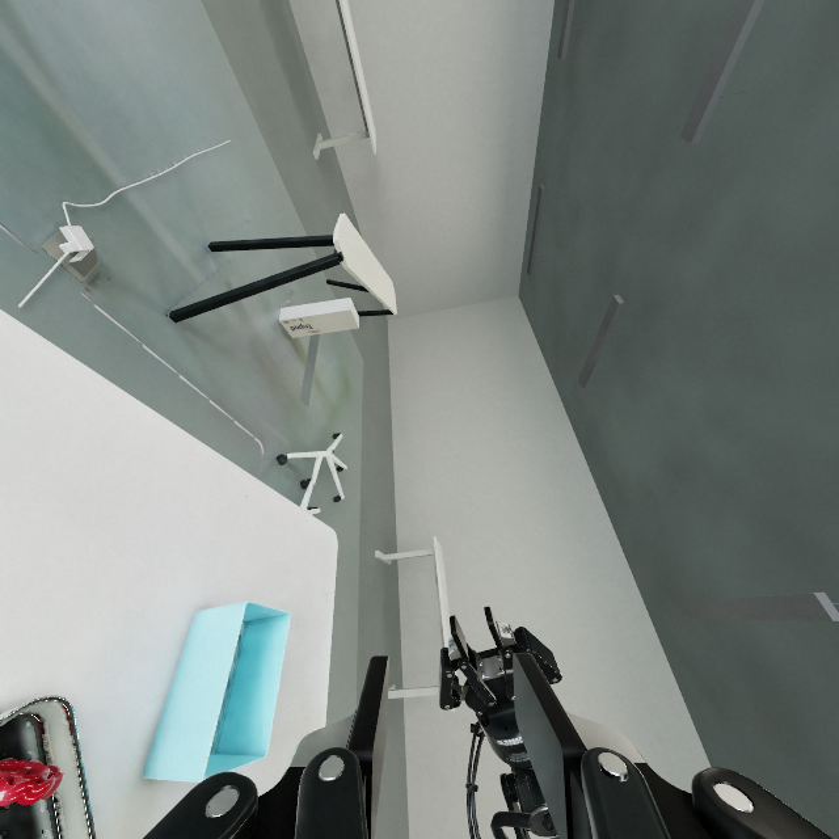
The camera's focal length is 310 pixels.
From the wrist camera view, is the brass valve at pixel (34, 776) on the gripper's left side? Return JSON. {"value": true}
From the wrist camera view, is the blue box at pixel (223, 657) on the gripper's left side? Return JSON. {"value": true}
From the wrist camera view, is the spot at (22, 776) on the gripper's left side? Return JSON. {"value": true}
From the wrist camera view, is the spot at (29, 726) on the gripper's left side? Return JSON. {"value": true}
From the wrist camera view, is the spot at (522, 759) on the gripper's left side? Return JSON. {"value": false}
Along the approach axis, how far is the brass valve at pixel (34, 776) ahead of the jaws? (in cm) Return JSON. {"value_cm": 10}
